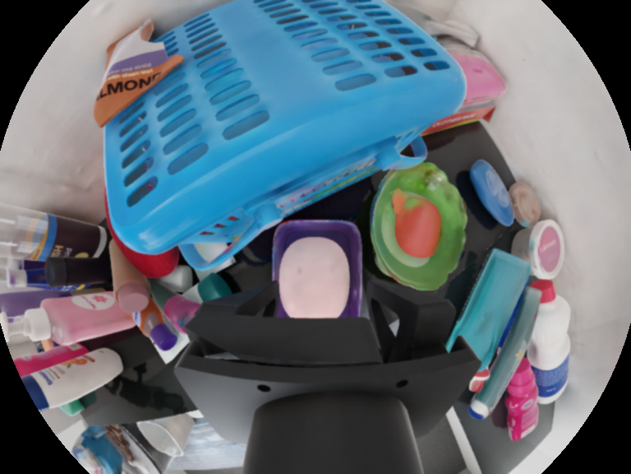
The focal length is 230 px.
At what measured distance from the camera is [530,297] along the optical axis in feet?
0.623

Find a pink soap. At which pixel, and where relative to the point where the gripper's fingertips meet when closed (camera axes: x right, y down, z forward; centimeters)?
(308, 279), offset (-1.1, -0.1, 3.3)

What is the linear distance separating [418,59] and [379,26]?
0.031 metres

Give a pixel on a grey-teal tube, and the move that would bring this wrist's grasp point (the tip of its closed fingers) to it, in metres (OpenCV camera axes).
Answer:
(499, 383), offset (0.231, 0.151, 0.016)

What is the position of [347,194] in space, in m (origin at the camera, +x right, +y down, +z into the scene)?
(0.034, -0.045, 0.233)

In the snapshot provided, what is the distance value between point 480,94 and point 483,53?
105mm

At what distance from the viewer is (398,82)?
7.5 centimetres

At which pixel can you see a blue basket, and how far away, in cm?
(241, 168), 7.3 cm

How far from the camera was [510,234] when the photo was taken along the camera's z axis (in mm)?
246

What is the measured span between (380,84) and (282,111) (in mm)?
42

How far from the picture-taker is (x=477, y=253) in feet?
0.751

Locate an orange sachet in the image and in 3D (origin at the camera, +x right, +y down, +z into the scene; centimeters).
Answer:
(131,74), at (-9.6, -8.5, 6.7)

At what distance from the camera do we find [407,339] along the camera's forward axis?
0.086m

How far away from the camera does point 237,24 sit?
0.262 ft

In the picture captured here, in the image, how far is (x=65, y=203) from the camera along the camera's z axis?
0.486ft

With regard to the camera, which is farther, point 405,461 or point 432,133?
point 432,133

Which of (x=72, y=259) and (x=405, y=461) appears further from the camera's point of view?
(x=72, y=259)

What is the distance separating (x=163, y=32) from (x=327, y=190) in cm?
19.1

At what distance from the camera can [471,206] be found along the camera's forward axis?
235 millimetres

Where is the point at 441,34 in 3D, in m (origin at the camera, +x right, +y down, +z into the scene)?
(0.144, -0.231, 0.153)

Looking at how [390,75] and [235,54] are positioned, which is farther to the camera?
[390,75]
